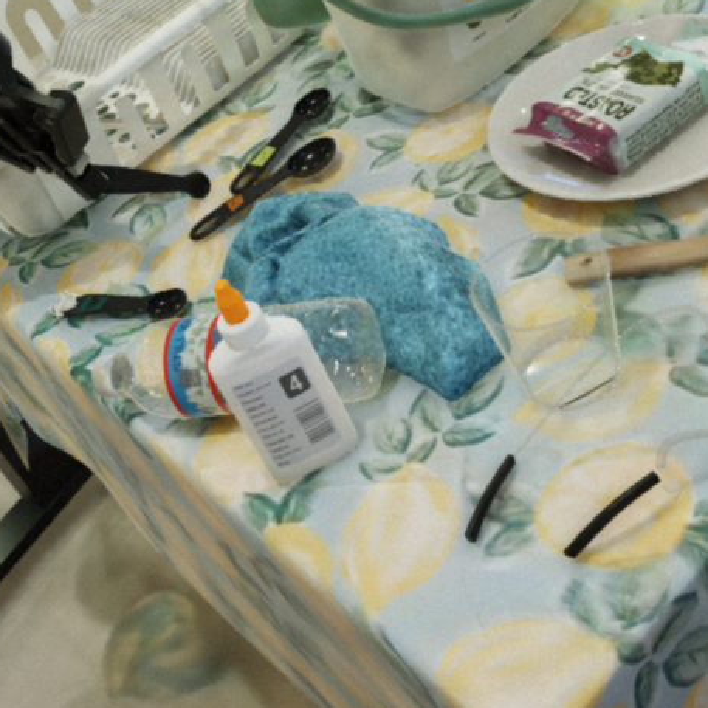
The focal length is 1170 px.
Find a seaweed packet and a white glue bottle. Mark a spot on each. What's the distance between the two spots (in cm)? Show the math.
Seaweed packet: pixel (625, 113), depth ≈ 80.7 cm
White glue bottle: pixel (301, 389), depth ≈ 67.6 cm
Difference across the image ≈ 27.7 cm
Depth difference = 80.7 - 67.6 = 13.1 cm
Total distance = √(difference across the image² + depth difference²) = √(27.7² + 13.1²) = 30.6 cm
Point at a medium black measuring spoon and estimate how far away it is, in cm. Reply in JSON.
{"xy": [319, 96], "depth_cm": 105.2}
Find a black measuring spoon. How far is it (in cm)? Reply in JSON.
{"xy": [197, 191], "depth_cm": 100.7}
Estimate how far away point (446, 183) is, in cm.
89.5
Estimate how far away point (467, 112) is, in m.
0.963
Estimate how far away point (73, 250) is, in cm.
101.6
